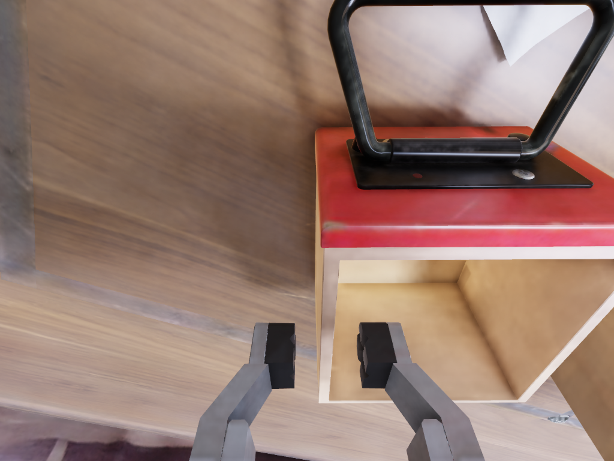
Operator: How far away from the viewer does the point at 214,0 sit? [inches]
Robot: about 5 inches
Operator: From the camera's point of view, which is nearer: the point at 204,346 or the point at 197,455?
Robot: the point at 197,455
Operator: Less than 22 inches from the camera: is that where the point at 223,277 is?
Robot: yes
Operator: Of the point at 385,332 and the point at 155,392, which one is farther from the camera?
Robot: the point at 155,392
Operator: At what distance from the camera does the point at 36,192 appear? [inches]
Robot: about 7 inches
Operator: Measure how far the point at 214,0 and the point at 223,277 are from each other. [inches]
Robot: about 7 inches
